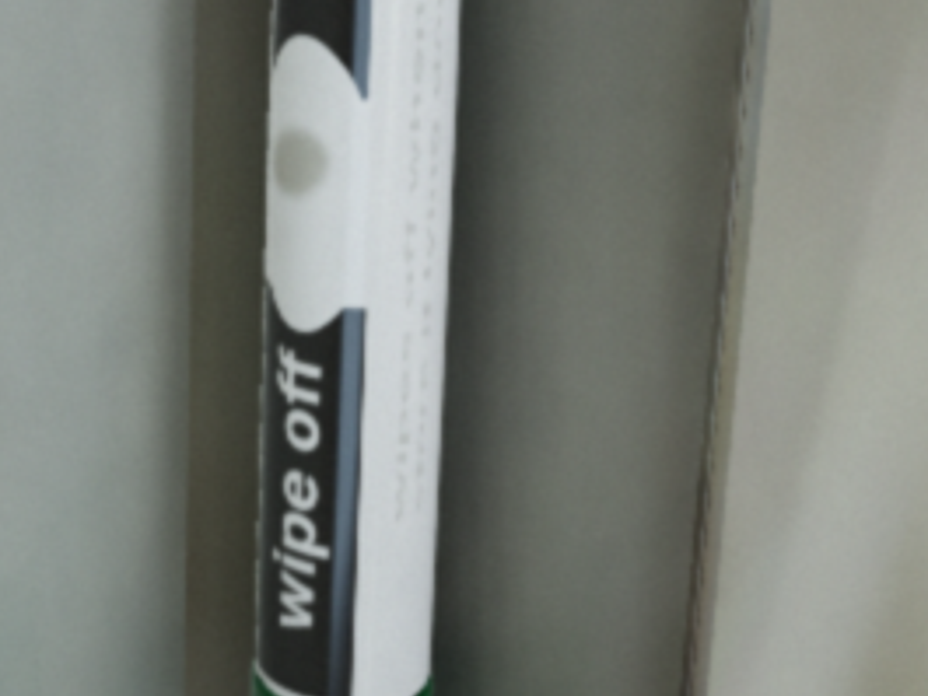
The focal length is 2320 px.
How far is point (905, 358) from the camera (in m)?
0.650
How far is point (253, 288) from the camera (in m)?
0.236
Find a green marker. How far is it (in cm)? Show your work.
Location: (330, 211)
Edges: (266, 175), (451, 181)
Size in the image = sqrt((451 - 266)**2 + (181 - 175)**2) = 185 px
True size ~ 1.7 cm
Depth = focal length * true size / size in the image = 2320 * 1.7 / 185 = 21.3 cm
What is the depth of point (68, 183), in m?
0.217
